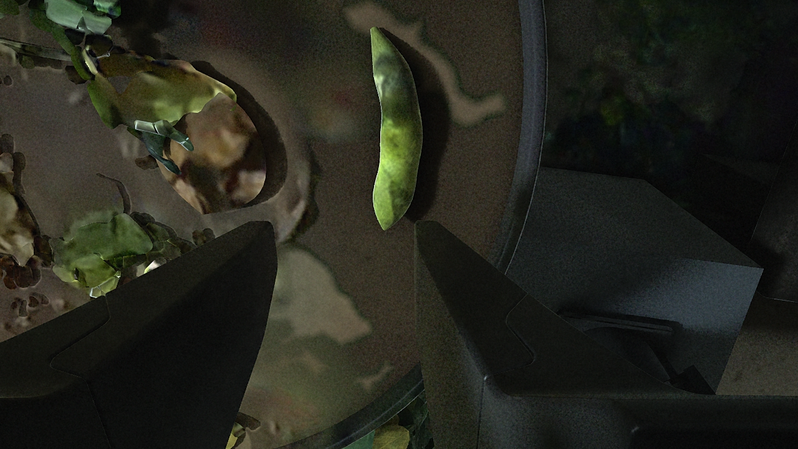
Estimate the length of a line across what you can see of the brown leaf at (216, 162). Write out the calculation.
Actual span ≈ 2.9 cm
Edges: (185, 113), (243, 204)
Span in the image = √((243 − 185)² + (204 − 113)²) = 108 px
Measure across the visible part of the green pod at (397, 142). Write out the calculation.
Actual span ≈ 4.5 cm
Edges: (396, 48), (398, 220)
Span in the image = √((398 − 396)² + (220 − 48)²) = 172 px
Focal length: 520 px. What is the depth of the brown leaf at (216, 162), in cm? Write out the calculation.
Distance from the camera = focal length × actual span / span in the image = 520 × 2.9 / 108 = 14.0 cm
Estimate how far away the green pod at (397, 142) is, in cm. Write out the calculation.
Distance from the camera = focal length × actual span / span in the image = 520 × 4.5 / 172 = 13.6 cm
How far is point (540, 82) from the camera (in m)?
0.127
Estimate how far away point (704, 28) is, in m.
0.411
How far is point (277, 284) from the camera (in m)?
0.163
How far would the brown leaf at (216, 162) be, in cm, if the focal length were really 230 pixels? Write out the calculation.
Distance from the camera = focal length × actual span / span in the image = 230 × 2.9 / 108 = 6.2 cm
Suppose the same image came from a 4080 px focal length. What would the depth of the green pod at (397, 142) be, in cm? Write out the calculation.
Distance from the camera = focal length × actual span / span in the image = 4080 × 4.5 / 172 = 106.7 cm
